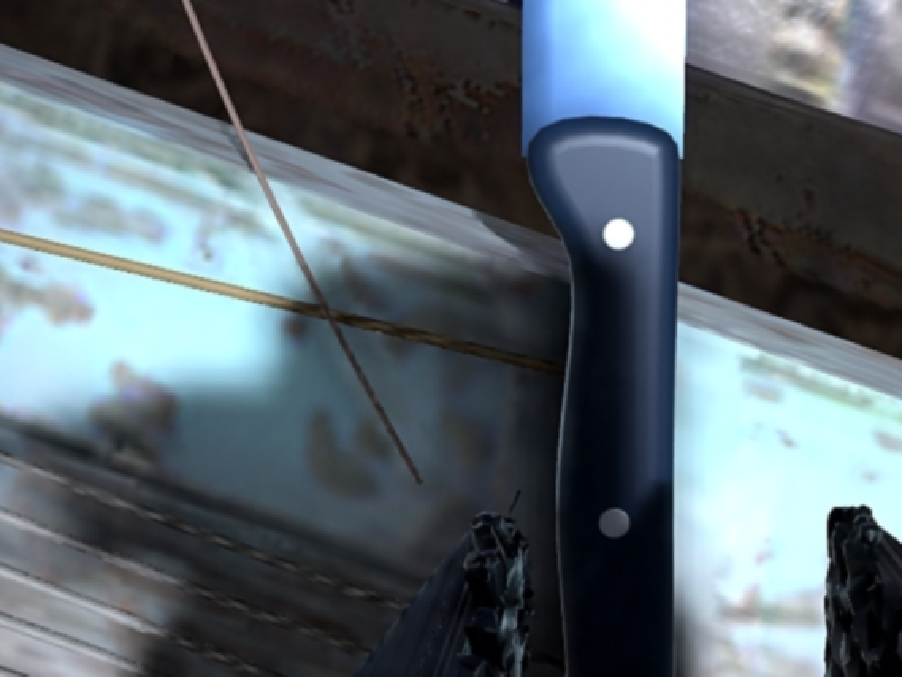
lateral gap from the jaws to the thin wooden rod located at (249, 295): 5.6cm left
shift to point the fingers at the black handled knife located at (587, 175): 0.8cm left and 1.2cm up
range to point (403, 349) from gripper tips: 7.6cm
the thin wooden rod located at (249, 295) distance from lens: 17.2cm
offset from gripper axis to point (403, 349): 3.5cm left and 1.7cm down
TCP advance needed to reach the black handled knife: 6.2cm
